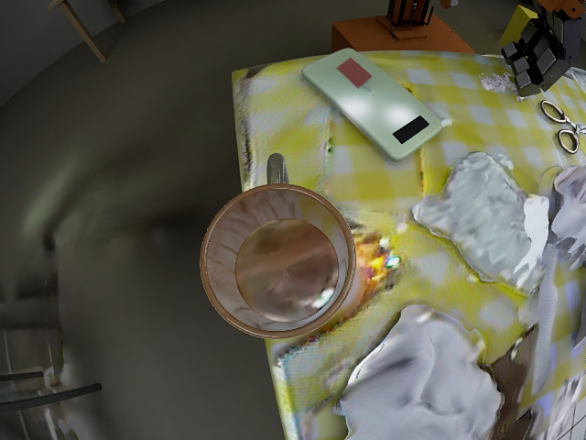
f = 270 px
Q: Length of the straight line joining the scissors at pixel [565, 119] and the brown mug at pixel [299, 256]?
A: 0.441 m
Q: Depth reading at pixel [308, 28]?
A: 1.365 m
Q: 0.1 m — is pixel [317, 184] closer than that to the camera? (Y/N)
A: N
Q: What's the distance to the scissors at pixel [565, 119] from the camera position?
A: 0.228 m
